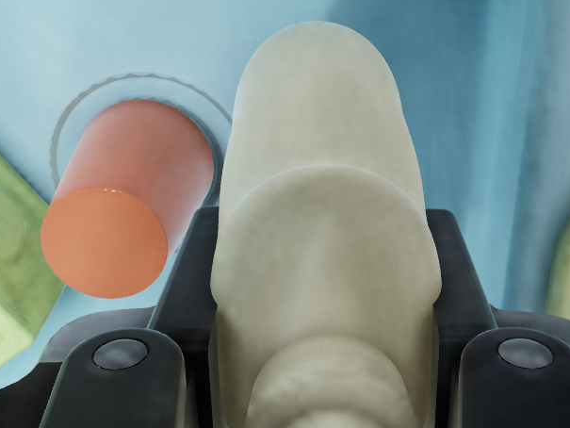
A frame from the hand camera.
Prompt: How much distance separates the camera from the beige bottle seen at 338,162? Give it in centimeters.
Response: About 10 centimeters

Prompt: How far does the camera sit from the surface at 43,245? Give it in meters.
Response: About 0.20 meters

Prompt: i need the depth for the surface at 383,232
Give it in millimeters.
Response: About 87 millimeters

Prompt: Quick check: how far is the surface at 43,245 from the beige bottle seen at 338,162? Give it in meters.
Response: About 0.12 meters

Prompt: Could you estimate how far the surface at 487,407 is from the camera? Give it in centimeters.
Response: About 7 centimeters

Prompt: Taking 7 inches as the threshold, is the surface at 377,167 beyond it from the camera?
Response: No

